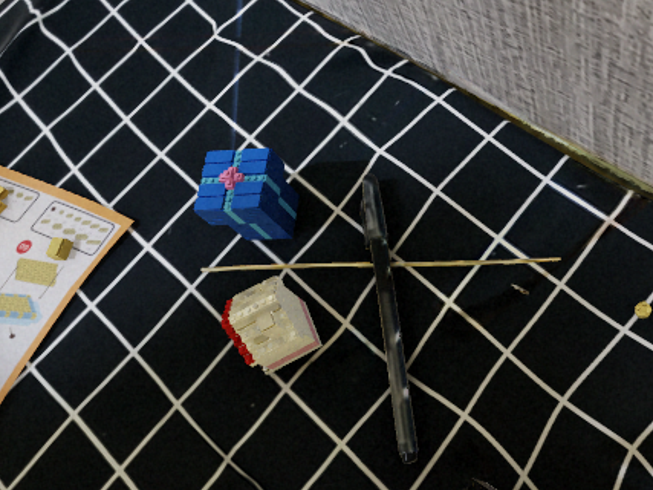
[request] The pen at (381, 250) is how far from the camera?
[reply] 0.335 m
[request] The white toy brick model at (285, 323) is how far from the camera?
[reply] 0.312 m
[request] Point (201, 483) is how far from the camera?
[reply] 0.335 m
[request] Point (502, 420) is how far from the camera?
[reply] 0.287 m
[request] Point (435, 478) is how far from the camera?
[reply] 0.290 m
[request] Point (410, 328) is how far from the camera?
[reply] 0.324 m
